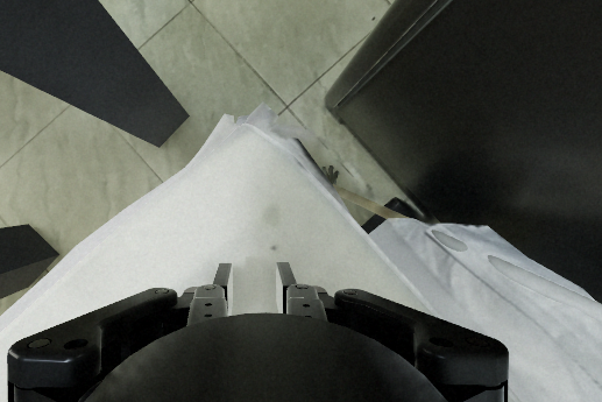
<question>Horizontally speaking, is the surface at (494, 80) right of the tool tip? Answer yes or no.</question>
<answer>Yes</answer>
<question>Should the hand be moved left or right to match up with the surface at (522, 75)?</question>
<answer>That's right.</answer>
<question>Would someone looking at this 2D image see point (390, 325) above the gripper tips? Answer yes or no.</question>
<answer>No.</answer>
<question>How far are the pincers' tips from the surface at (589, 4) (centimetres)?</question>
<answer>Roughly 37.5cm.</answer>
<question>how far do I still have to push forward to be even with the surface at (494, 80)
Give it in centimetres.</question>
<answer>27.2cm along the approach axis.</answer>
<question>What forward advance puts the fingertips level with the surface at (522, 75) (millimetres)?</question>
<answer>The surface at (522, 75) is 231mm ahead.</answer>
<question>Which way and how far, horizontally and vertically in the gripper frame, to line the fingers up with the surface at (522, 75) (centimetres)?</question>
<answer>Move 31.7cm right and 17.1cm up.</answer>
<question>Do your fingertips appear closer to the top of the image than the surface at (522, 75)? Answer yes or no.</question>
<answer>No.</answer>
